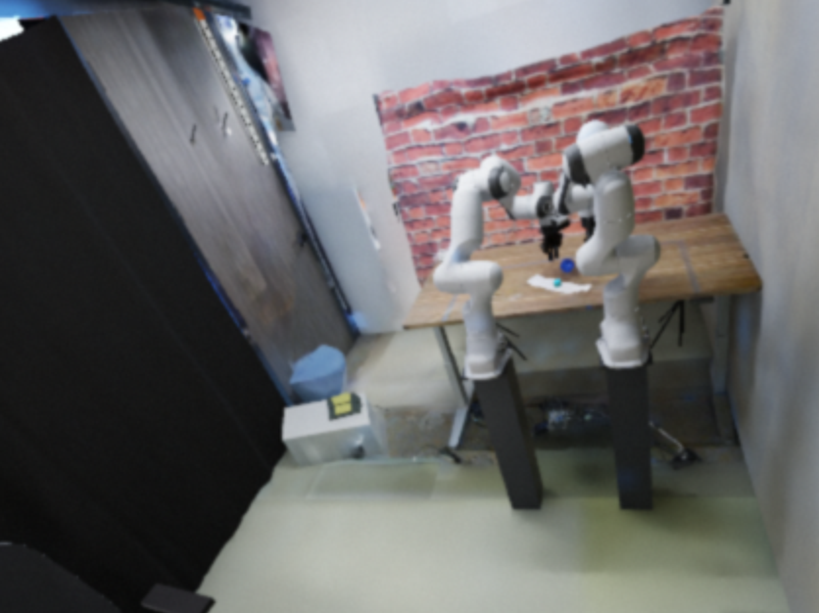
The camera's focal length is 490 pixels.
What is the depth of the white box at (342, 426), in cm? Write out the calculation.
Physical size ≈ 56.1 cm
Opposite edges: (282, 437), (377, 421)
Apparent size = √((377 − 282)² + (437 − 421)²) = 96 px
Depth = focal length × physical size / apparent size = 490 × 56.1 / 96 = 286.3 cm
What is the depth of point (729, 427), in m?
2.399
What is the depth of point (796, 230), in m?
1.461
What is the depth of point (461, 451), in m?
2.784
